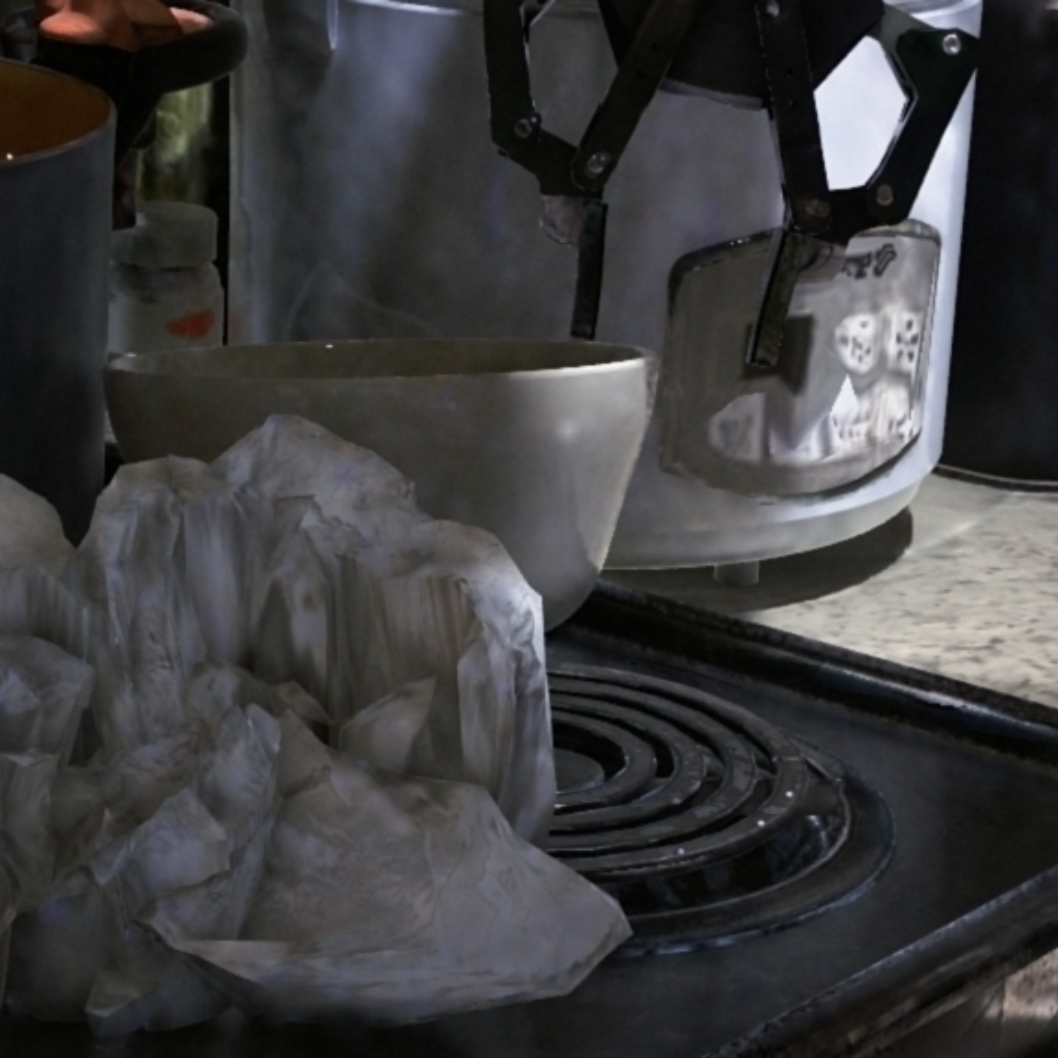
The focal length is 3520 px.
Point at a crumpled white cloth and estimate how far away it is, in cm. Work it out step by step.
Pixel: (300, 783)
Endpoints: (123, 465), (240, 1011)
Size in pixels = sqrt((240 - 123)^2 + (1011 - 465)^2) = 558 px
Real size: about 12.9 cm
Depth = focal length * real size / size in pixels = 3520 * 12.9 / 558 = 81.4 cm
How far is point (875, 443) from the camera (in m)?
1.192
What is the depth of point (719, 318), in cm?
114.2
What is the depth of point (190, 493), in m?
0.804
